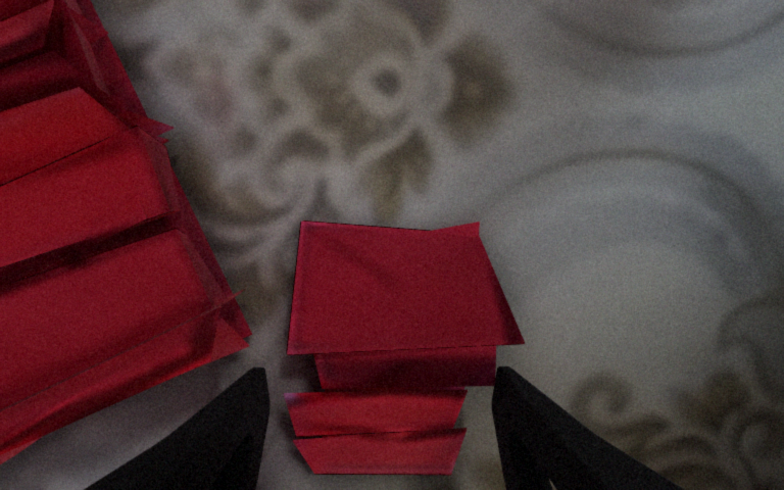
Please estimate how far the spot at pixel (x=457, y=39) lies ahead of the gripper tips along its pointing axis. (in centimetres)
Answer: The axial distance from the jaws to the spot at pixel (x=457, y=39) is 5.3 centimetres.
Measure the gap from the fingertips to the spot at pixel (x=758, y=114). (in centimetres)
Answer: Distance from the claw tips to the spot at pixel (x=758, y=114) is estimated at 13.5 centimetres.
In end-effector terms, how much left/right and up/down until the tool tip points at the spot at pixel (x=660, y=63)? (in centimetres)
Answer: In the wrist camera view, aligning the jaws with the spot at pixel (x=660, y=63) takes a move of 8.2 centimetres to the right and 7.3 centimetres up.
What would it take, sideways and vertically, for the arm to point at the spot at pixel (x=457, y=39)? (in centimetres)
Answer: Getting the TCP in line with the spot at pixel (x=457, y=39) takes 2.3 centimetres to the right and 7.9 centimetres up.
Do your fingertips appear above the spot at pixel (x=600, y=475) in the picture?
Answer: Yes.
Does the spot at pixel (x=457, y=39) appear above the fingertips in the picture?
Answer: Yes.
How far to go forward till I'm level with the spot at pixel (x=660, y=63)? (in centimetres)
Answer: Along the tool axis, the spot at pixel (x=660, y=63) sits beyond the tool tip by 5.1 centimetres.
